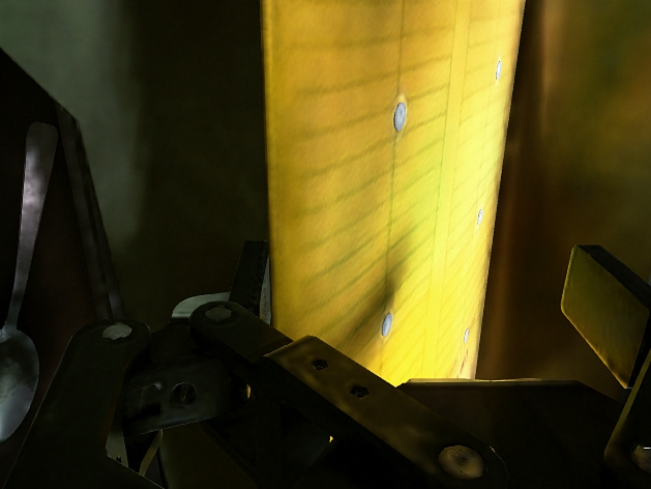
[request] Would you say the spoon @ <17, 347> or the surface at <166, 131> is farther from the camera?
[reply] spoon @ <17, 347>
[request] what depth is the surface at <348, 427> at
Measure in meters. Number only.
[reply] 0.079
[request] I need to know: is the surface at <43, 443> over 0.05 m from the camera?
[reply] yes
